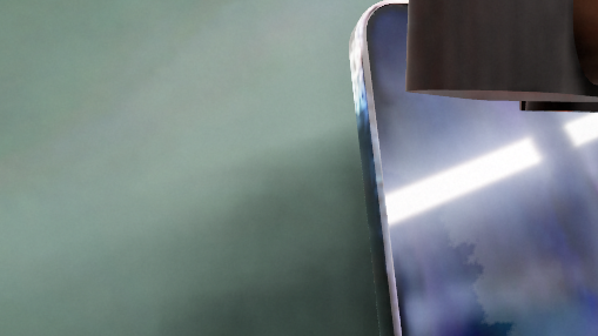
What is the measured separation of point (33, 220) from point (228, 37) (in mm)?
56

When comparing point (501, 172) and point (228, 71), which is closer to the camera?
point (501, 172)

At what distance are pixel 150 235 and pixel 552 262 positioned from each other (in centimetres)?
7.4

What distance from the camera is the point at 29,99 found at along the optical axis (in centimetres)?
14.4

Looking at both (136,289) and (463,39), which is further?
(136,289)

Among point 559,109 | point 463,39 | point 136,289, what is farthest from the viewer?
point 136,289

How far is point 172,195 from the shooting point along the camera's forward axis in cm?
14.5

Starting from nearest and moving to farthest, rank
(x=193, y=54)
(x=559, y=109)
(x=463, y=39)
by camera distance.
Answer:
(x=463, y=39) < (x=559, y=109) < (x=193, y=54)

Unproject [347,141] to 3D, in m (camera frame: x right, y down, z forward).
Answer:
(0.011, -0.006, 0.160)

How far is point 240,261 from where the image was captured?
144 mm

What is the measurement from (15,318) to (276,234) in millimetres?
50

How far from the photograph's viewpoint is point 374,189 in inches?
4.31

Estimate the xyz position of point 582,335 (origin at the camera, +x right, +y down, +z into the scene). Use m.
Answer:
(0.043, 0.026, 0.109)

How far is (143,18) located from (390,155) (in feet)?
0.234

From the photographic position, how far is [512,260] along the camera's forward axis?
11.1 cm

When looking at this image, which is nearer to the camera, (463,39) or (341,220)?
(463,39)

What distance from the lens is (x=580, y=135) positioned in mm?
123

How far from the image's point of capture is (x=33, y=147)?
0.141 metres

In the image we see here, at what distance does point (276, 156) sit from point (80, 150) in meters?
0.039

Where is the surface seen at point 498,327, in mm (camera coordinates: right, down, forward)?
(29, 23, 106)

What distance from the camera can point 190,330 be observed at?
13.7cm

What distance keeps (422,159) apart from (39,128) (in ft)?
0.245

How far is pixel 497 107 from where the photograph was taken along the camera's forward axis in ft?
0.397
